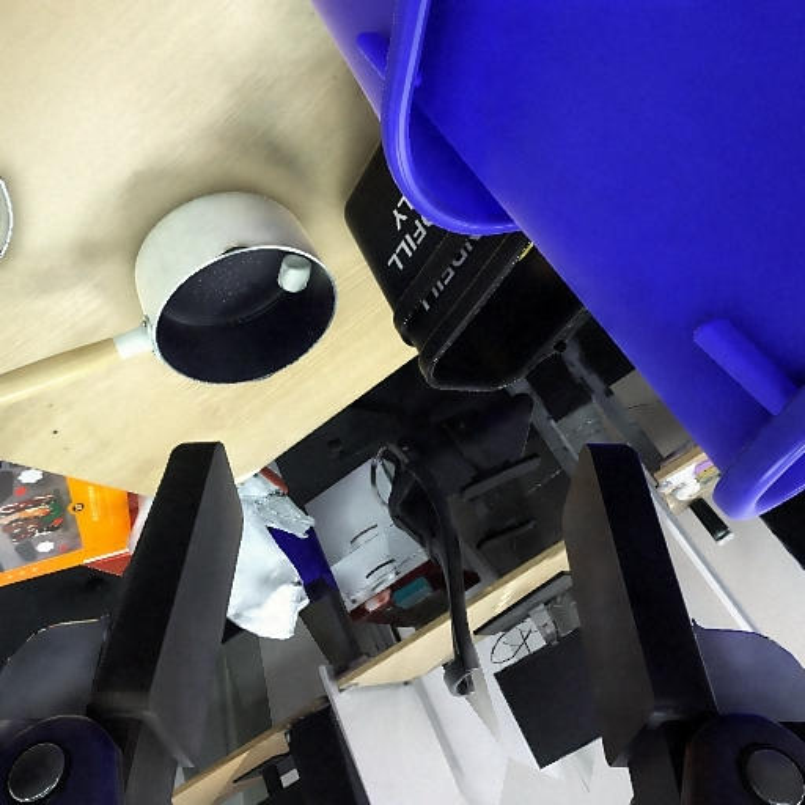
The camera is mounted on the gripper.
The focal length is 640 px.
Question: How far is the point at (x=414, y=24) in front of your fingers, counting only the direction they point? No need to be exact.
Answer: Approximately 0.13 m

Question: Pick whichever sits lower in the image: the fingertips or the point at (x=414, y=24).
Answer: The fingertips

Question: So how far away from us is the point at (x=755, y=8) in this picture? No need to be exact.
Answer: Approximately 0.11 m

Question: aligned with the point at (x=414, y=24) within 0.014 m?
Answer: No

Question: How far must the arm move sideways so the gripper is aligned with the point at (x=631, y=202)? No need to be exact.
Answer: Right: 0.05 m

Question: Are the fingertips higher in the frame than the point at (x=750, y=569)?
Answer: Yes

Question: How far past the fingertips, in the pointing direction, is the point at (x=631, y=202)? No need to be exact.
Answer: Approximately 0.07 m

